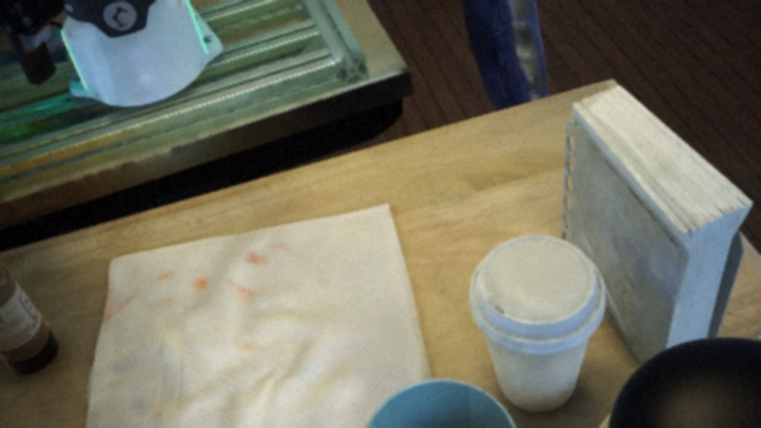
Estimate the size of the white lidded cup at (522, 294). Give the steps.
Real size ≈ 8.8 cm
Endpoints: (469, 294), (604, 294)
Apparent size = 604 - 469 = 135 px
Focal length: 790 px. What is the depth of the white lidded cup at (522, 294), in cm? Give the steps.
Depth = focal length · real size / apparent size = 790 · 8.8 / 135 = 51.5 cm
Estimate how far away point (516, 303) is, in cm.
51.2
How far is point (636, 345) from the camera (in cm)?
59.6
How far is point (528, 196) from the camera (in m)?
0.743
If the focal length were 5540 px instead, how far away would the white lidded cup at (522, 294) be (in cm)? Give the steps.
Depth = focal length · real size / apparent size = 5540 · 8.8 / 135 = 361.1 cm
